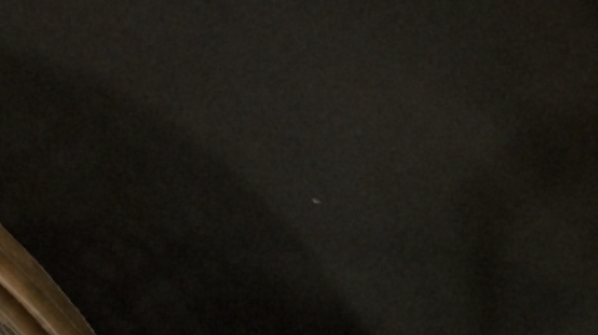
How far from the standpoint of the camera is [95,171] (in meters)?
0.205

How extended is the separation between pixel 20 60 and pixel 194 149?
2.9 centimetres

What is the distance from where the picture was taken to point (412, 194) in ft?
0.680

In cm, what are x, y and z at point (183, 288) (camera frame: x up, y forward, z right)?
(-1.8, 20.5, -1.7)

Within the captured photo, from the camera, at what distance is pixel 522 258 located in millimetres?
208

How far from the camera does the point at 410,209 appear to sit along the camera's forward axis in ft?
0.680

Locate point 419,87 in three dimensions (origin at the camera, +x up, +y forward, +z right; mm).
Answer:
(12, 208, 19)

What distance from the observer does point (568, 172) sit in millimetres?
209

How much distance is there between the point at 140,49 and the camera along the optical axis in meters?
0.206

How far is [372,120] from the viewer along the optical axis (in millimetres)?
207

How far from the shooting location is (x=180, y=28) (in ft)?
0.678

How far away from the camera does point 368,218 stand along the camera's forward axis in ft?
0.679

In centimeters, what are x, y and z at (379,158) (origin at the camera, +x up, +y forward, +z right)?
(0.1, 20.7, 1.2)
